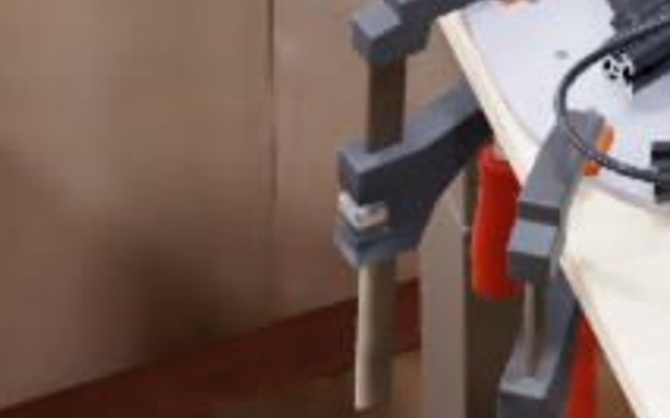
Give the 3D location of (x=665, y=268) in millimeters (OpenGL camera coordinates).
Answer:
(139, -25, -1855)

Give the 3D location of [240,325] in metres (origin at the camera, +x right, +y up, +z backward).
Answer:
(-0.063, -0.078, -2.978)

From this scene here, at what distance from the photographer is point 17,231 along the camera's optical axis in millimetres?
2836

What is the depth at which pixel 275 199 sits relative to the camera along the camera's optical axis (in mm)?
2923

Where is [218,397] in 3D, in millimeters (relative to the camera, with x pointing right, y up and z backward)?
(-80, -131, -3067)

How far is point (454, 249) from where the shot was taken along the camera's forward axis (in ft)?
7.581

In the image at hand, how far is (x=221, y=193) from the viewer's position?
9.489 feet

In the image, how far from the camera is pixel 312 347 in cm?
307.6

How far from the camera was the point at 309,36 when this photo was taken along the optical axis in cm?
283.8

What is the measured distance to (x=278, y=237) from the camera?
294.2 cm

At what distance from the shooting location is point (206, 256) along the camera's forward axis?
292.3 cm

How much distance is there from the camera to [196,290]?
2939 millimetres

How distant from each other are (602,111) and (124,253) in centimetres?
100.6
